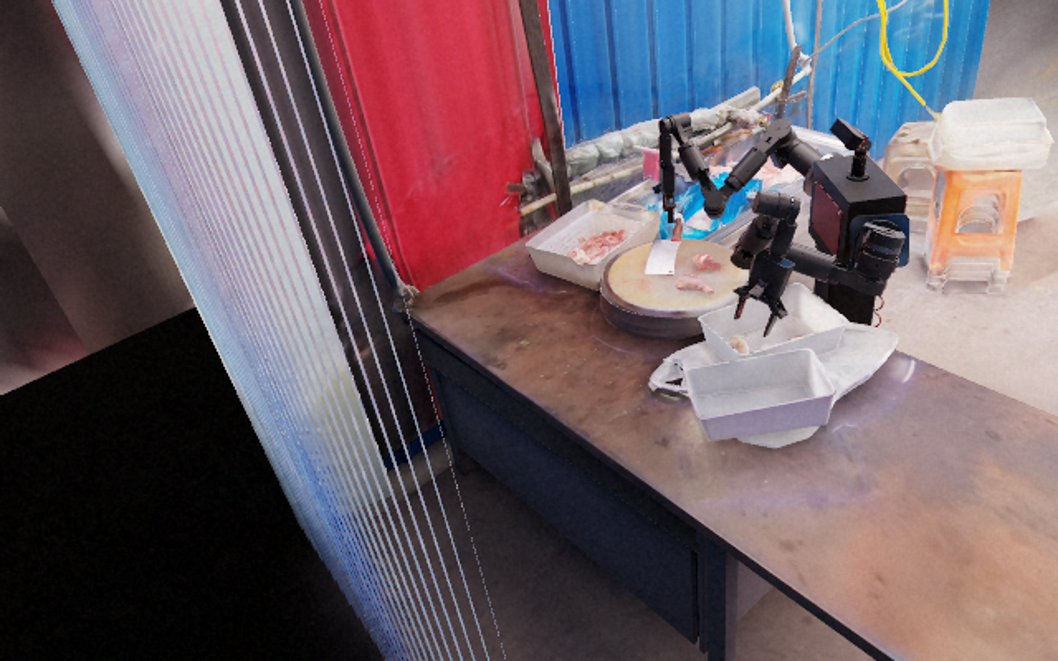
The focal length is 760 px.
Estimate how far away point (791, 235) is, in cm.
191.1
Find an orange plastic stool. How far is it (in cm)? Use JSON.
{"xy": [987, 199], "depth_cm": 332.5}
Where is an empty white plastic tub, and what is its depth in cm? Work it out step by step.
Pixel: (744, 394)
Endpoints: (692, 406), (833, 383)
Size in pixels = sqrt((833 - 692)**2 + (406 - 383)**2) = 143 px
Actual size ~ 34.1 cm
Depth = focal length * actual size / size in pixels = 760 * 34.1 / 143 = 181.2 cm
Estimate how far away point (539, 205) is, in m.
2.885
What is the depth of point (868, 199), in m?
2.217
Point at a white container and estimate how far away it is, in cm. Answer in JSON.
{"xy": [1029, 154], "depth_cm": 318.4}
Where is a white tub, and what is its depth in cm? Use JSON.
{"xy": [991, 129], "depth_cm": 314.2}
